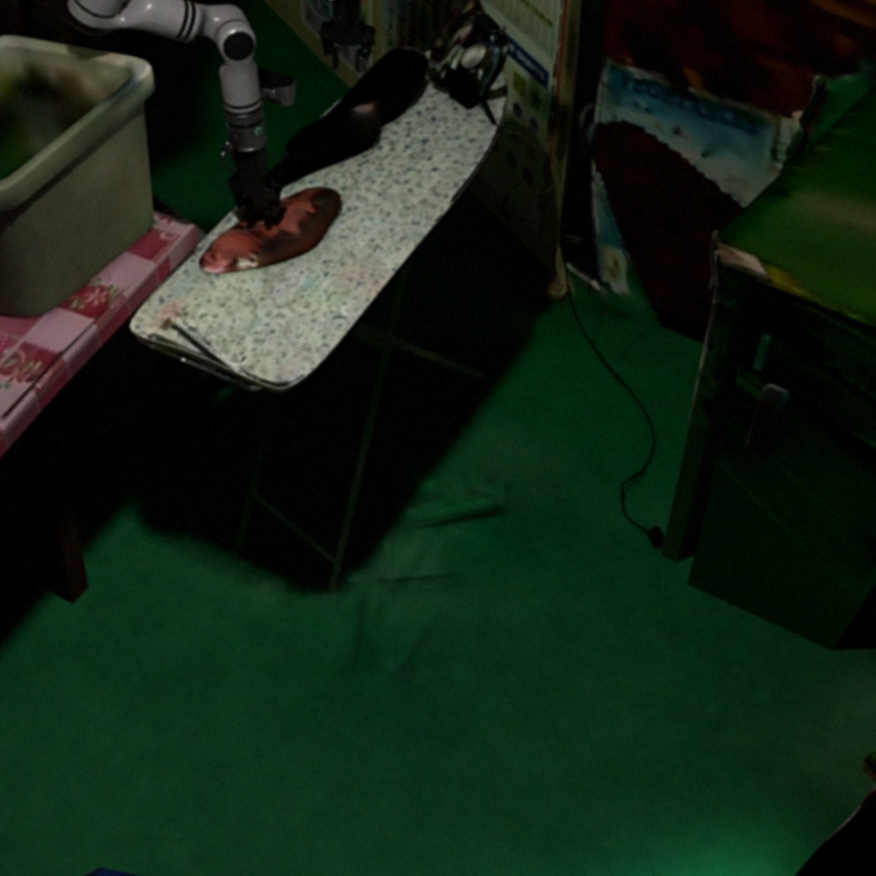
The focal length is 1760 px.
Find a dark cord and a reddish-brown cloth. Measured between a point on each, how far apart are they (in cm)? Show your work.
Dark cord: at (656, 532), depth ≈ 333.2 cm
Reddish-brown cloth: at (260, 250), depth ≈ 279.3 cm
Difference across the image ≈ 83.3 cm
Depth difference = 333.2 − 279.3 = 53.9 cm
Straight-line distance = √(difference across the image² + depth difference²) = √(83.3² + 53.9²) = 99.2 cm
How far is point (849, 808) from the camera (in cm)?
298.8
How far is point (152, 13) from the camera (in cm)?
249.3
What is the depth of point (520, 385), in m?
3.61
